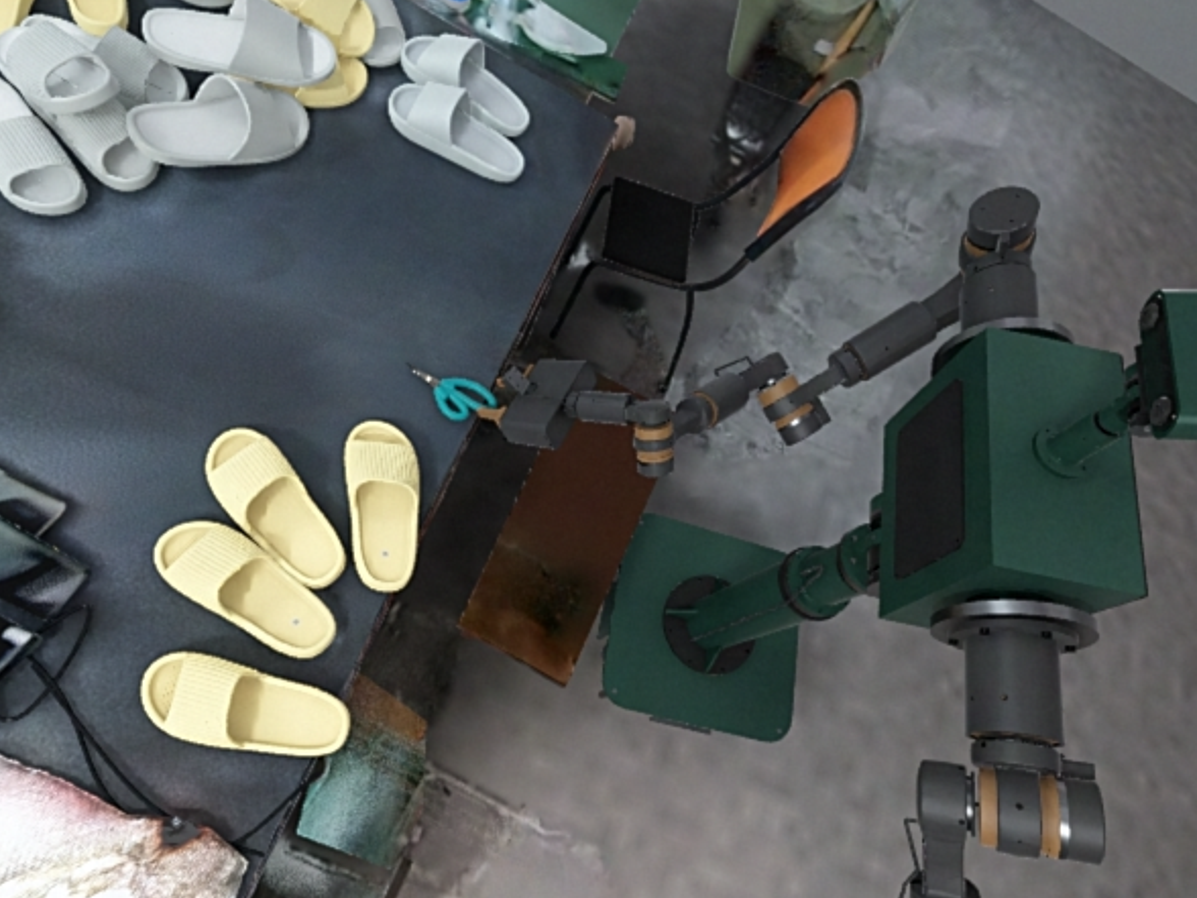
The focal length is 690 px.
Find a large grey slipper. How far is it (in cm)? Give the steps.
Pixel: (226, 135)
Edge pixels: (126, 124), (306, 114)
Span in the image = √((306 − 126)² + (124 − 114)²) = 180 px
Physical span ≈ 28.2 cm
Distance = focal length × physical span ÷ span in the image = 690 × 28.2 ÷ 180 = 108.1 cm
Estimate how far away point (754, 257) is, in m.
1.65
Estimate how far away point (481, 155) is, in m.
1.24
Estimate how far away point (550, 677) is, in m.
1.38
